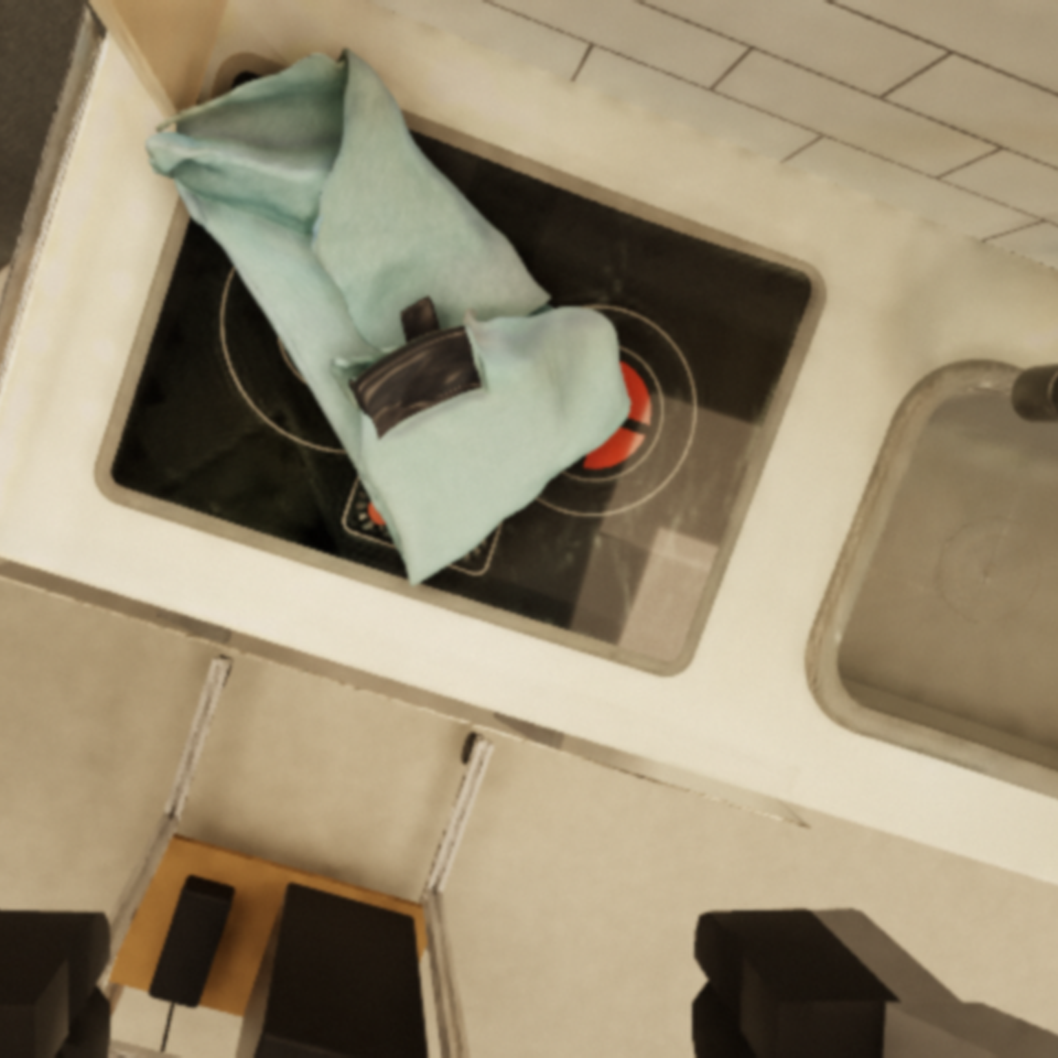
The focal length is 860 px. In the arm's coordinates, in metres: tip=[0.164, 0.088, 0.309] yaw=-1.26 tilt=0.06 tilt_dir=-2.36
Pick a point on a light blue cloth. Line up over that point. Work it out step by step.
Light blue cloth: pixel (303, 192)
Spot straight below the gripper: (372, 552)
Offset right in the picture: about -0.028 m
Offset up in the picture: about 0.144 m
Picture right, in the arm's axes = (cos(yaw), sin(yaw)) = (cos(-1.26), sin(-1.26)) = (0.306, -0.952)
Picture up, in the arm's axes = (-sin(yaw), cos(yaw)) = (0.952, 0.306)
Move = offset right * picture right + offset up * picture up = -0.028 * (0.306, -0.952) + 0.144 * (0.952, 0.306) = (0.129, 0.071) m
Target = tip + move = (0.164, 0.088) + (0.129, 0.071) = (0.293, 0.159) m
Length of the move = sqrt(0.129^2 + 0.071^2) = 0.147 m
Already lined up (within 0.02 m)? 0.147 >= 0.02, so no
